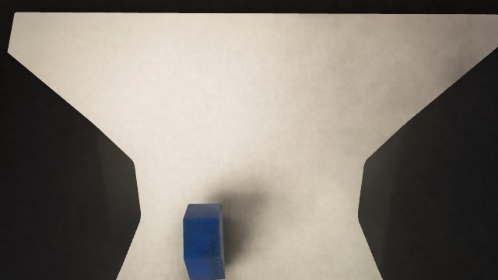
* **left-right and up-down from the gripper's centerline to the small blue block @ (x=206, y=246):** left 1.0 cm; down 2.7 cm
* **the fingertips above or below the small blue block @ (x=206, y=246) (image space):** above
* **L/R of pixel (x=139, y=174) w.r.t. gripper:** left
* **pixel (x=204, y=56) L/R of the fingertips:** left
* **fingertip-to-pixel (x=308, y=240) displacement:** right 1.8 cm; down 4.3 cm; forward 3.9 cm
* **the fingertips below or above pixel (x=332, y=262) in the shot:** above
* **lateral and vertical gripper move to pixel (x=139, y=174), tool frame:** left 3.4 cm; down 2.7 cm
